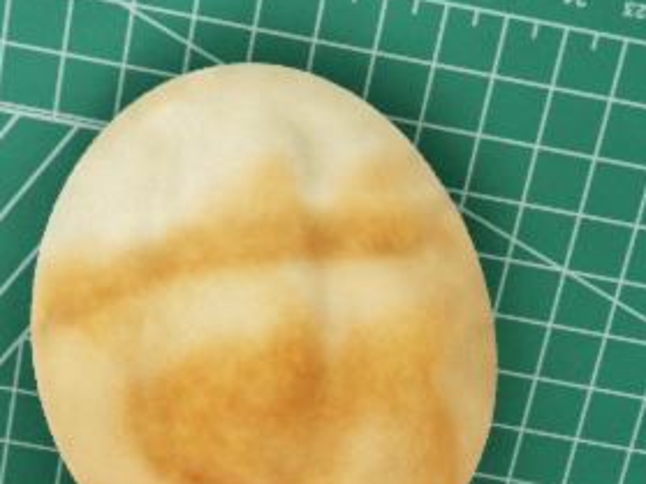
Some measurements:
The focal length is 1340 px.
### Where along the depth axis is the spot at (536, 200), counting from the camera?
22.8 cm.

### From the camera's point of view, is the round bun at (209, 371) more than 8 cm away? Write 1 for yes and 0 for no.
1

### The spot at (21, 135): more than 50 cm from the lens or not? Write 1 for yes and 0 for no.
0

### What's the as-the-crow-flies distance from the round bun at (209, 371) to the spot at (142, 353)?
1.2 cm.

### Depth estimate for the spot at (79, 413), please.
19.7 cm.

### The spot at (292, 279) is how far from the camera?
18.7 cm.

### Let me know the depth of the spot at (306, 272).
18.8 cm.

